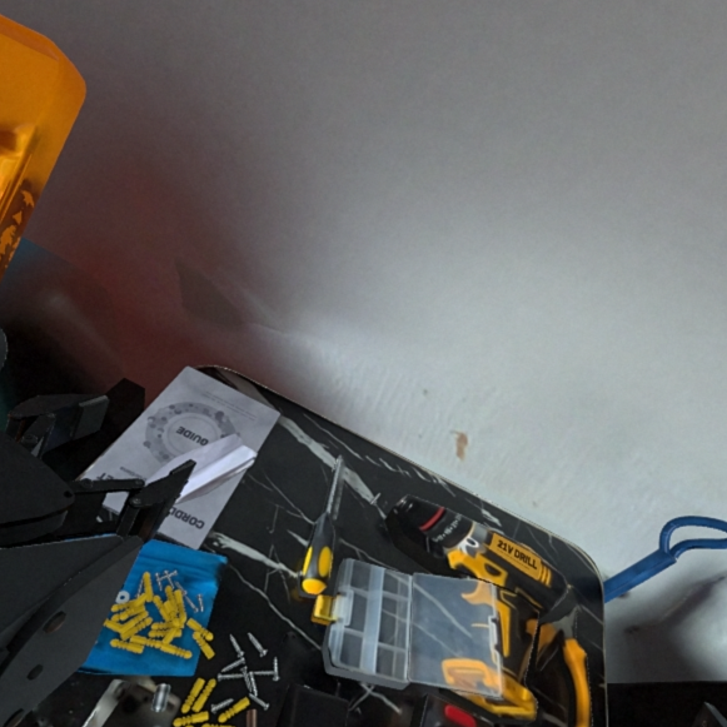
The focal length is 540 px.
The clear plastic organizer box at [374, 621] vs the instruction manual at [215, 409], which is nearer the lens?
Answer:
The clear plastic organizer box
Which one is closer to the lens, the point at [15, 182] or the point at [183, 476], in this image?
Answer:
The point at [183, 476]
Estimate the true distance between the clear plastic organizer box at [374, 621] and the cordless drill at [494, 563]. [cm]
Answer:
12.8 centimeters
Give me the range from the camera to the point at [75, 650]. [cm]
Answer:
24.6 centimeters
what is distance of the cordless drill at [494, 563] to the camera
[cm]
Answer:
50.7 centimeters
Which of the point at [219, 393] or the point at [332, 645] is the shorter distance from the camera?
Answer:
The point at [332, 645]
